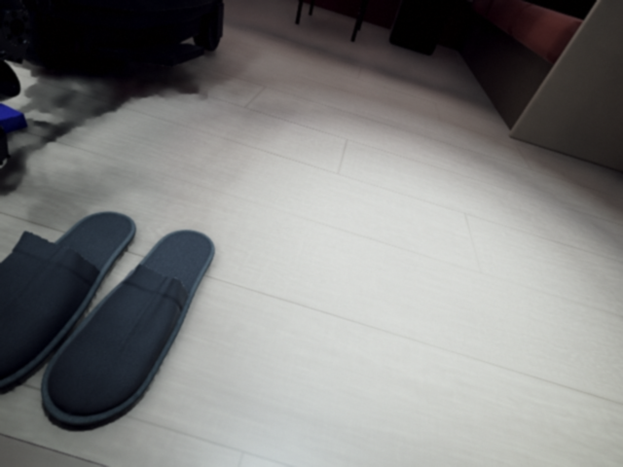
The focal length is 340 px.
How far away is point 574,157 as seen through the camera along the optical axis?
1.279m

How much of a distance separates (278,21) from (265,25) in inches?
7.07

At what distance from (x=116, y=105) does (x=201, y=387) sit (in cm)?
70.4

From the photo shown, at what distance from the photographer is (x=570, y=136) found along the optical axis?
4.057 feet

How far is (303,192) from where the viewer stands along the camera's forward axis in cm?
70.4

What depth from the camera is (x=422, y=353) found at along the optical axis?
480 millimetres

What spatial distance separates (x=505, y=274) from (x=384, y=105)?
793 millimetres

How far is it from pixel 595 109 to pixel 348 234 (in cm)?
114.0

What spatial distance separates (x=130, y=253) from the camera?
0.490 meters

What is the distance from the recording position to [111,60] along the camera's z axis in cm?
96.1

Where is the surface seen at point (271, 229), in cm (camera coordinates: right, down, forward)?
(-7.1, -0.8, 59.8)

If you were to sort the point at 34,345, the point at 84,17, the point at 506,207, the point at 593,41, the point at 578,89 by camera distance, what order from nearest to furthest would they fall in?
1. the point at 34,345
2. the point at 84,17
3. the point at 506,207
4. the point at 593,41
5. the point at 578,89

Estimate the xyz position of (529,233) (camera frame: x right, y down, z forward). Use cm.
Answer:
(51.2, -0.1, 79.5)

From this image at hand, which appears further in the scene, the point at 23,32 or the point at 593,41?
the point at 593,41

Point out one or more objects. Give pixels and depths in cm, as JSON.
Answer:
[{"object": "grey slipper", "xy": [164, 292], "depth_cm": 37.7}]

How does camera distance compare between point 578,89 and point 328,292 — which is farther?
point 578,89

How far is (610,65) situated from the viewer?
108.3cm

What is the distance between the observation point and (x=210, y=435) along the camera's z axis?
34.7 centimetres
